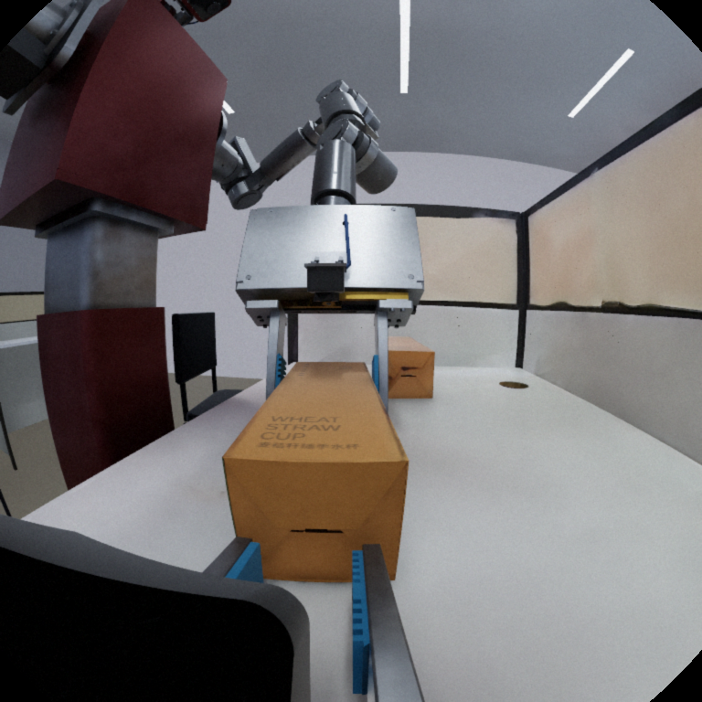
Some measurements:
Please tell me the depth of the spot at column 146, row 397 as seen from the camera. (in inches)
12.8 in
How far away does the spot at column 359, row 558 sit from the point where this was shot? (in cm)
8.2 cm
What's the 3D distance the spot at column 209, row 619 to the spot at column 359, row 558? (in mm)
80 mm
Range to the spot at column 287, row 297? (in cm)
24.2 cm
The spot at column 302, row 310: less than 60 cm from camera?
Yes
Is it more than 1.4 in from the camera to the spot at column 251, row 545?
Yes
